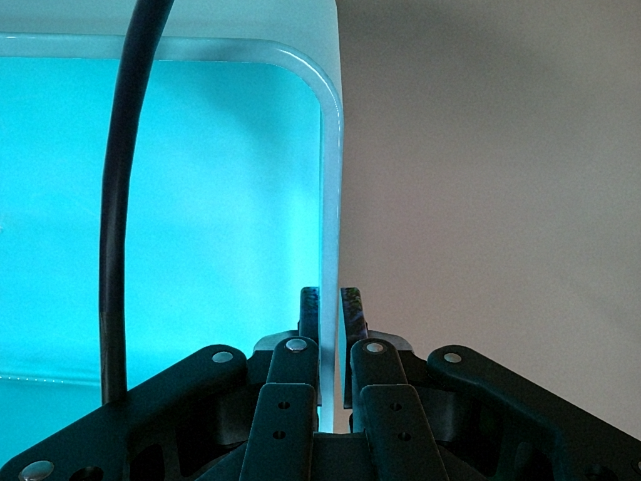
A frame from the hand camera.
- What is the depth value of the surface at column 441, row 443?
A) 7 cm
B) 14 cm
C) 10 cm
D) 5 cm
- B) 14 cm
- what is distance of the surface at column 462, row 324 to the camera
A) 33 cm
B) 16 cm
C) 48 cm
D) 23 cm
- A) 33 cm
- Which is nearer to the camera, would you say: the surface at column 338, row 11 or the surface at column 424, row 480?
A) the surface at column 338, row 11
B) the surface at column 424, row 480
- B) the surface at column 424, row 480
- closer to camera: the surface at column 546, row 126 or the surface at column 400, row 370?
A) the surface at column 400, row 370
B) the surface at column 546, row 126
- A) the surface at column 400, row 370
- If I'm looking through this camera, how far away is the surface at column 81, row 269?
A) 43 cm
B) 17 cm
C) 11 cm
D) 27 cm
- D) 27 cm
